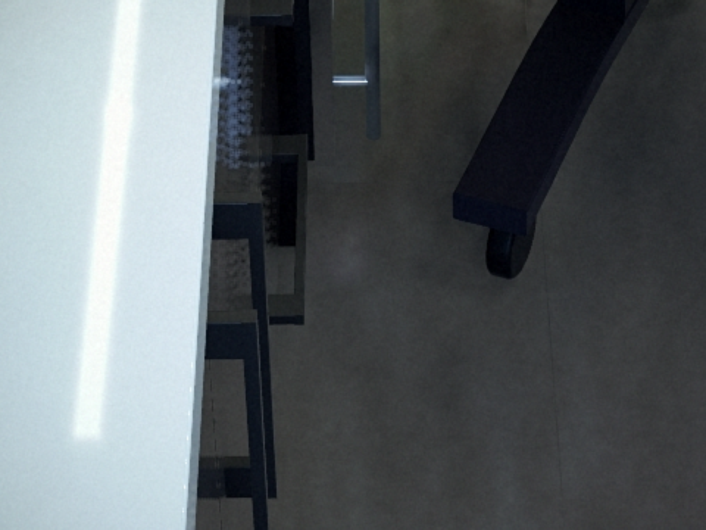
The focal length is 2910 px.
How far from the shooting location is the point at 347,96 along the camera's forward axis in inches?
111.82

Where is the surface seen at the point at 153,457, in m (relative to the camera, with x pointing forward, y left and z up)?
(1.266, 0.087, -0.084)

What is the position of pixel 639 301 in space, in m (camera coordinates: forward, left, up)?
(2.610, -0.256, -0.032)

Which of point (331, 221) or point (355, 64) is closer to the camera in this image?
point (331, 221)

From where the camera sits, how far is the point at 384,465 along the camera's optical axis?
2.462 meters

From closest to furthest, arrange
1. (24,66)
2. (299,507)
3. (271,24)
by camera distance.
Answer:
1. (24,66)
2. (271,24)
3. (299,507)

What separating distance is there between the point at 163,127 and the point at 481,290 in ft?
3.967

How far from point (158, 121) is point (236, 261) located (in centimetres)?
40.6

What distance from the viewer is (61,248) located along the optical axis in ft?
4.497

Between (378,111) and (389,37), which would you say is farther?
(389,37)

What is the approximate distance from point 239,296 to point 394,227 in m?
0.833

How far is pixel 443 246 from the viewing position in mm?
2671

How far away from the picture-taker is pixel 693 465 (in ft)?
8.052

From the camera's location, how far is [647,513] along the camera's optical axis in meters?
2.415

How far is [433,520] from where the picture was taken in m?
2.413

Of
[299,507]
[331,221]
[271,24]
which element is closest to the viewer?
[271,24]

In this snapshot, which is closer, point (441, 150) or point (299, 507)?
point (299, 507)

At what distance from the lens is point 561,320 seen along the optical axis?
259.3 cm

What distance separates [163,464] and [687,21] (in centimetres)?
174.1

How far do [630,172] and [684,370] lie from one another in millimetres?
271

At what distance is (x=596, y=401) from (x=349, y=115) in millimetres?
454

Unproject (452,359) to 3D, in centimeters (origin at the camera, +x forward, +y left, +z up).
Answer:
(255.7, -8.7, -8.3)

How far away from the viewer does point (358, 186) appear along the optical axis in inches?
107.79
